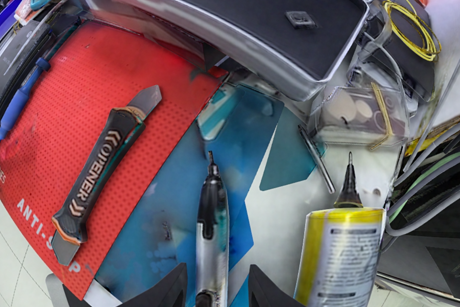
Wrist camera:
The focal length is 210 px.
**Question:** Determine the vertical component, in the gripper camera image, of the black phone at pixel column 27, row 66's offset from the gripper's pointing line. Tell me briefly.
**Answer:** 14.1 centimeters up.

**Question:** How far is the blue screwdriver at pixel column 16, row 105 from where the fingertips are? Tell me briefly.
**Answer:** My estimate: 21.4 centimeters.

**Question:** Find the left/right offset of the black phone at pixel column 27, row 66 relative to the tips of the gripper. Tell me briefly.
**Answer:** Around 18.1 centimeters left.

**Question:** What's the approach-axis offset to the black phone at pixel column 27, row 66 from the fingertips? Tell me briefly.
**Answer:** 6.0 centimeters ahead.

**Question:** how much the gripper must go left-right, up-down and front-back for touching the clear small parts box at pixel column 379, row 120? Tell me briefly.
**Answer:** Move 10.4 centimeters right, 8.4 centimeters up and 3.1 centimeters forward.

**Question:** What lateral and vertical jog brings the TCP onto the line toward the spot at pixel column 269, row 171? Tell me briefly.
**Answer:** Roughly 3.0 centimeters right and 4.6 centimeters up.

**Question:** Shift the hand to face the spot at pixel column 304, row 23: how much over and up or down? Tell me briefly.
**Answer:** 4.1 centimeters right and 12.8 centimeters up, roughly.

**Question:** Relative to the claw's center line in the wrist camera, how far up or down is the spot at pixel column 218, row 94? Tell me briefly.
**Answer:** Moving 9.2 centimeters up aligns it.

